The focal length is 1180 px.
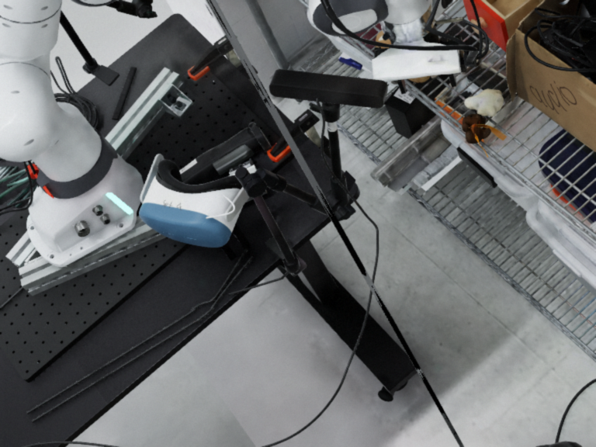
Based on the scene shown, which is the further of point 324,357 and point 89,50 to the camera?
point 89,50

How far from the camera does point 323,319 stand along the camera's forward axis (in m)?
2.67

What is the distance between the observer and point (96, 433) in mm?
2814

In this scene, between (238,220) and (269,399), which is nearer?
(238,220)

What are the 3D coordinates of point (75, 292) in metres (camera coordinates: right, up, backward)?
(-0.389, -0.120, -2.063)

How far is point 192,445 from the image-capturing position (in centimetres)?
272.5

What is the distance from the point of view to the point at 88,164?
1.93 m

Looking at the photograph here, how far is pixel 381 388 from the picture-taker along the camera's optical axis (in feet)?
8.71

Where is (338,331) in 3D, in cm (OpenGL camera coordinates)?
(9.1, -24.3, -264.6)

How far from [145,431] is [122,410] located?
88mm

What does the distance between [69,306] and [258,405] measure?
2.590 ft

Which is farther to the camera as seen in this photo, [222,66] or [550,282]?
[550,282]

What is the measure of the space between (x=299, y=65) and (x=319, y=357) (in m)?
0.76

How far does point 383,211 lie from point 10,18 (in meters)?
1.42

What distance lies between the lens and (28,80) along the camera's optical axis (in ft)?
5.75

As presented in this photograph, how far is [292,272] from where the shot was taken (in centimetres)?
195.1

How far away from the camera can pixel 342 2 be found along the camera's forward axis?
1.72 m
